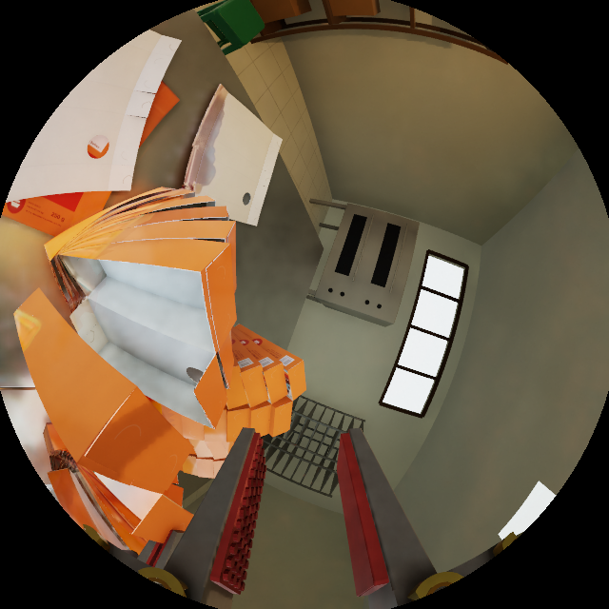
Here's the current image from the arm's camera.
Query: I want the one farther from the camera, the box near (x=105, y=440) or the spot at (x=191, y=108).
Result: the spot at (x=191, y=108)
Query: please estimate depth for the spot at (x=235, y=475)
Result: 1.8 inches
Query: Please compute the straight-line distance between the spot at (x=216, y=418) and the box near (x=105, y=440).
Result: 6.8 inches
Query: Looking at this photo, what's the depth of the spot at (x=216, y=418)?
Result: 8.2 inches
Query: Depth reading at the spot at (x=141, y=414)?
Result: 3.0 inches
